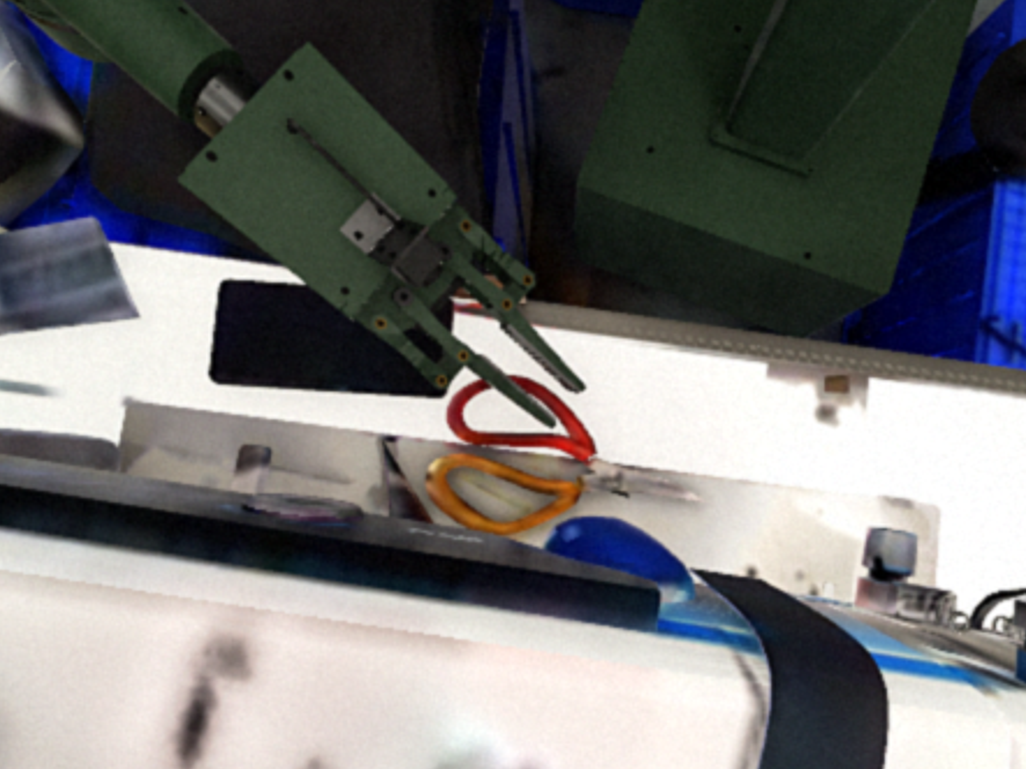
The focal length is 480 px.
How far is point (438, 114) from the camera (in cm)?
54.7
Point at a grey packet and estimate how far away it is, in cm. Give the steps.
Location: (15, 262)
Endpoints: (37, 227), (56, 328)
Span in the image = √((56 − 37)² + (328 − 227)²) = 103 px
Physical span ≈ 7.7 cm
Distance from the camera = focal length × physical span / span in the image = 480 × 7.7 / 103 = 35.9 cm
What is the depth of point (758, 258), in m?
0.800
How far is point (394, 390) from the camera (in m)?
0.346
